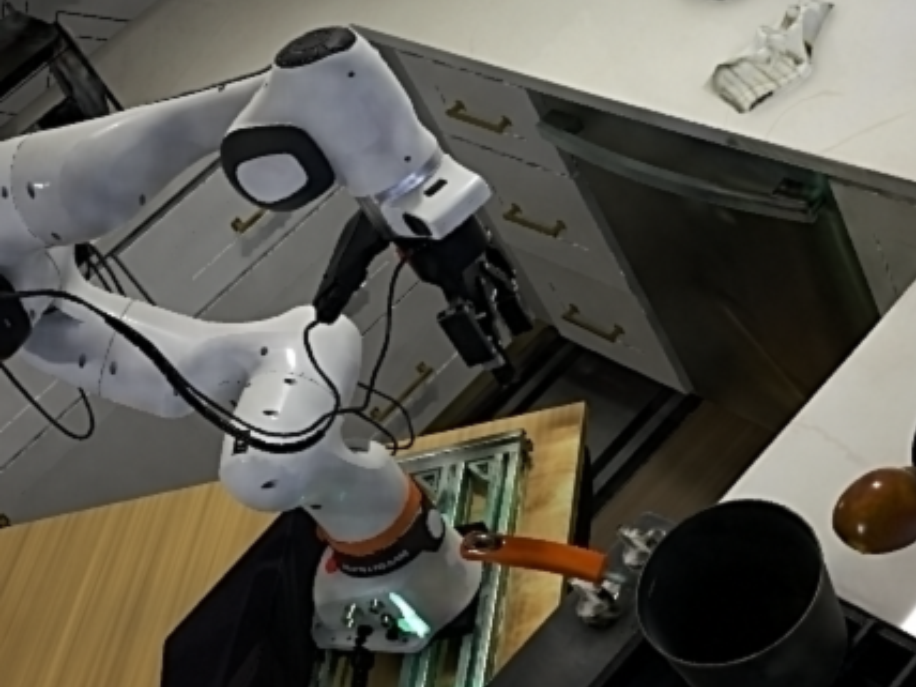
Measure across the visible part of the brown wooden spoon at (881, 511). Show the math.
Physical size ≈ 6.8 cm
Endpoints: (881, 468), (881, 553)
Size in pixels = 553 − 468 = 85 px
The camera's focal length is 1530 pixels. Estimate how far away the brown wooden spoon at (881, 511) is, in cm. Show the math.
Depth = focal length × physical size / size in pixels = 1530 × 6.8 / 85 = 122.4 cm
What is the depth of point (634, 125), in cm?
222.9
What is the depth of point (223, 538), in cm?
216.2
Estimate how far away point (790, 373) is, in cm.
246.4
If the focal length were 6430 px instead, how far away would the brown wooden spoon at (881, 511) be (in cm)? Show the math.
Depth = focal length × physical size / size in pixels = 6430 × 6.8 / 85 = 514.4 cm
